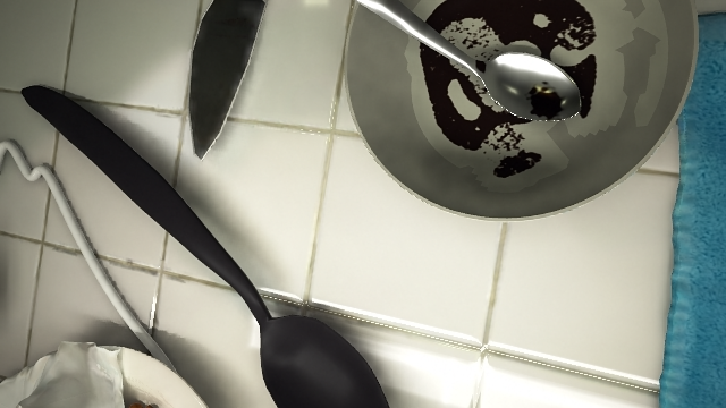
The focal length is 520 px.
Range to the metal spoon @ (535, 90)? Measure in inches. 10.6 inches
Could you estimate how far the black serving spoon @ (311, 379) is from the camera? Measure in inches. 12.4 inches
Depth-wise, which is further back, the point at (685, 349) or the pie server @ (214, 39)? The pie server @ (214, 39)
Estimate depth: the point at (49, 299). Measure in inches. 15.2 inches
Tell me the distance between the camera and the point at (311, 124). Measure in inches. 12.7 inches
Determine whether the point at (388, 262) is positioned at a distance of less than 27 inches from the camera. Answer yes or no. Yes
